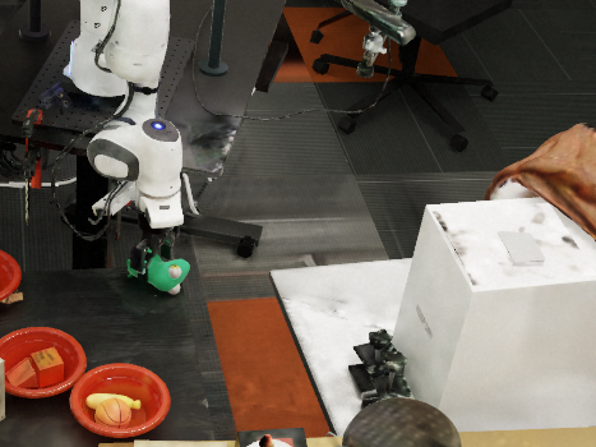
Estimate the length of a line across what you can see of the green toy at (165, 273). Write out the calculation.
True size ≈ 6.5 cm
Endpoints: (159, 289), (172, 260)
Apparent size = √((172 − 159)² + (289 − 260)²) = 32 px
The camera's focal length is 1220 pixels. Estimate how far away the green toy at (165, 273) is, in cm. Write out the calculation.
Distance = focal length × true size ÷ apparent size = 1220 × 6.5 ÷ 32 = 247.8 cm
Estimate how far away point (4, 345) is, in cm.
224.5
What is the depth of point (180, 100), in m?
2.750
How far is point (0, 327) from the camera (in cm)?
234.9
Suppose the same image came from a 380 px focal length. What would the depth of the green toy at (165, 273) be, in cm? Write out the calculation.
Distance = focal length × true size ÷ apparent size = 380 × 6.5 ÷ 32 = 77.2 cm
